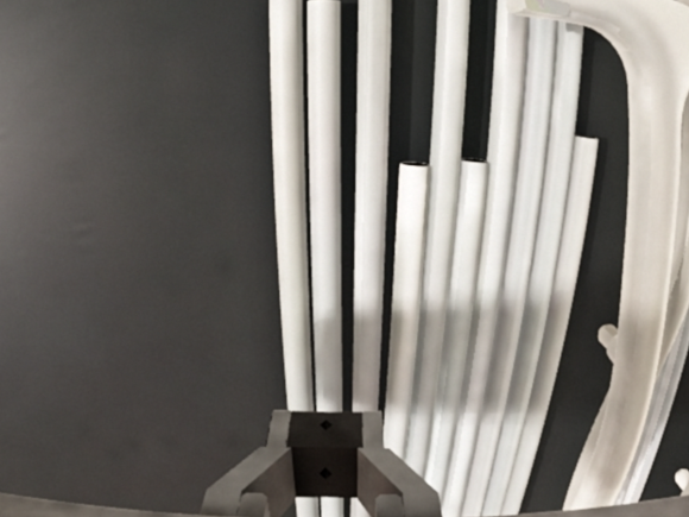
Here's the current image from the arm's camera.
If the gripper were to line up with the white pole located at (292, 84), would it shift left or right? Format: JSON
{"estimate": "left"}
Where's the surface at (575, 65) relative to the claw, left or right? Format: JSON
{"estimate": "right"}
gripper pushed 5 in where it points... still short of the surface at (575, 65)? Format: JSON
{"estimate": false}
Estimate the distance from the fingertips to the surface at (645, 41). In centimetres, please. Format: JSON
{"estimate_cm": 13.6}
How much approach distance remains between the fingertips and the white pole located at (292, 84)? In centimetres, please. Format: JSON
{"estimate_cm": 4.6}
